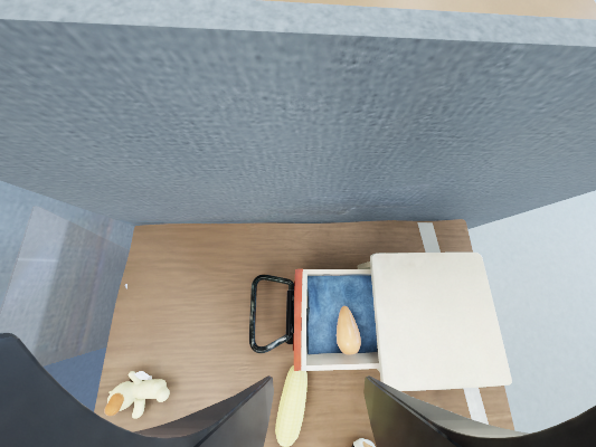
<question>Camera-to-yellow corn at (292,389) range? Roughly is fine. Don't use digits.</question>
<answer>twenty-nine centimetres</answer>
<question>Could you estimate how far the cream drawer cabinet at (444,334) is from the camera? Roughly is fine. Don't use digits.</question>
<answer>twenty-four centimetres</answer>
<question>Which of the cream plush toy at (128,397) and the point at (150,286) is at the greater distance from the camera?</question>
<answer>the point at (150,286)</answer>
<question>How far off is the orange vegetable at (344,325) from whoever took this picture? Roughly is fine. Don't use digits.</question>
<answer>twenty-seven centimetres</answer>
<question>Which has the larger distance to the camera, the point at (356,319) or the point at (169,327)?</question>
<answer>the point at (169,327)</answer>
